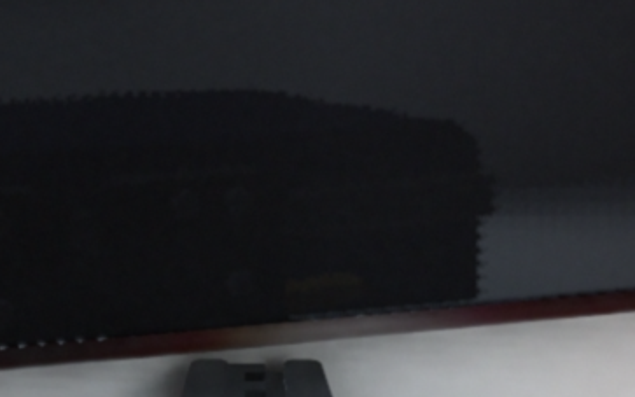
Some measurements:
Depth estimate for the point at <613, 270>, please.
3.9 inches.
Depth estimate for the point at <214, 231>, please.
3.5 inches.
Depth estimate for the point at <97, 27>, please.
3.2 inches.
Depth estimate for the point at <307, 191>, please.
3.5 inches.
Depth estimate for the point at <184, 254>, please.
3.4 inches.
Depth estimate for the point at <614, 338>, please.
4.6 inches.
